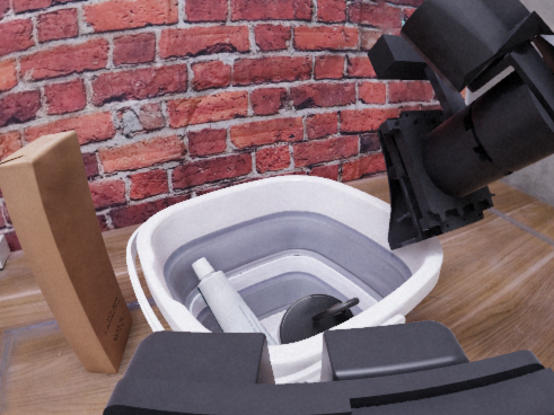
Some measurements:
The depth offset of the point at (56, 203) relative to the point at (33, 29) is -0.183 metres.
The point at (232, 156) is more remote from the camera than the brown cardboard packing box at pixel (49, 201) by 0.482 metres.
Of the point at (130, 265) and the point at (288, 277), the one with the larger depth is the point at (288, 277).
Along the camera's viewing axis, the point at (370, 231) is 0.354 metres out.
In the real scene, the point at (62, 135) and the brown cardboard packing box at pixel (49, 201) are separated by 0.081 metres, point to point.
